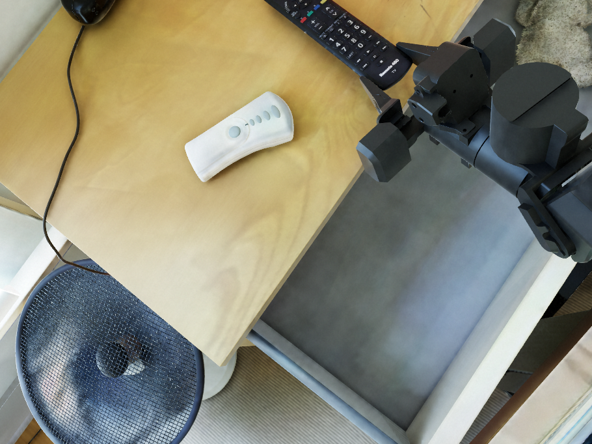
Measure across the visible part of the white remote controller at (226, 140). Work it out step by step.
Real size: about 12.7 cm
Edges: (188, 159), (290, 110)
Size in the image = sqrt((290 - 188)^2 + (159 - 110)^2) = 113 px
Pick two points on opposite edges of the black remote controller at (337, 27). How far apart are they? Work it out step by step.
Real size: about 5.0 cm
Edges: (324, 47), (349, 12)
Size in the image = sqrt((349 - 324)^2 + (47 - 12)^2) = 43 px
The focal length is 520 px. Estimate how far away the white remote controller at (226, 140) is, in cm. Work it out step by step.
Distance = focal length * real size / size in the image = 520 * 12.7 / 113 = 58.4 cm
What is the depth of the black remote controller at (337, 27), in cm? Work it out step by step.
Distance = focal length * real size / size in the image = 520 * 5.0 / 43 = 60.5 cm
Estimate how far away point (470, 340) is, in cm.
69.8
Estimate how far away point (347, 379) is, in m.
0.742
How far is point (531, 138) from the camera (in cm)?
38.5
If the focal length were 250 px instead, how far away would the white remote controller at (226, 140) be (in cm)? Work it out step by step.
Distance = focal length * real size / size in the image = 250 * 12.7 / 113 = 28.1 cm
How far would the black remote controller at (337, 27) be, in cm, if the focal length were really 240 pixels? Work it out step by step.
Distance = focal length * real size / size in the image = 240 * 5.0 / 43 = 27.9 cm
